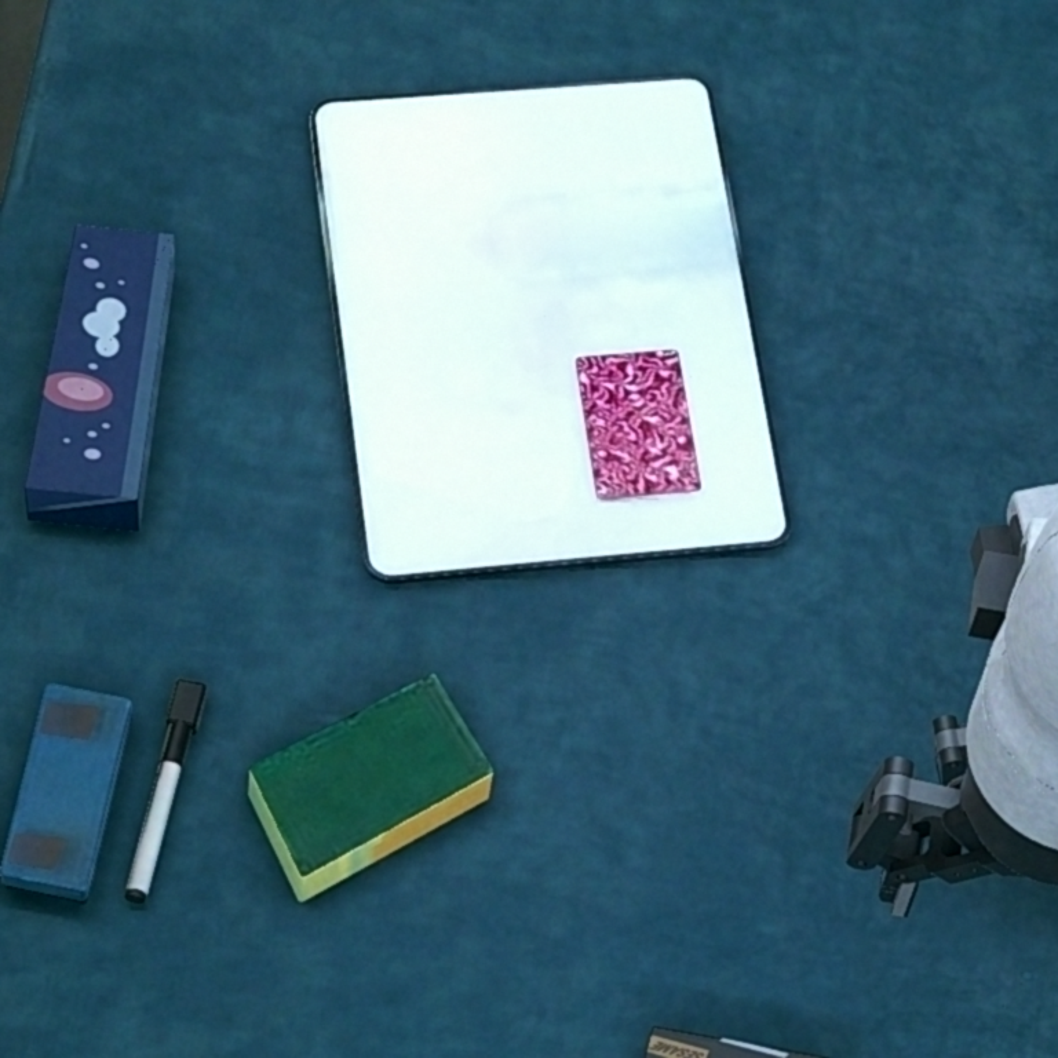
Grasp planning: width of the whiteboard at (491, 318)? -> Approx. 0.23 meters
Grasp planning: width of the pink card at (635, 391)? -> Approx. 0.06 meters
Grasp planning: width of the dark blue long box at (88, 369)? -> Approx. 0.06 meters
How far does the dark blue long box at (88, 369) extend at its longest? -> Approx. 0.17 meters
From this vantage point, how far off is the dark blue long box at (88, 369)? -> Approx. 1.85 meters
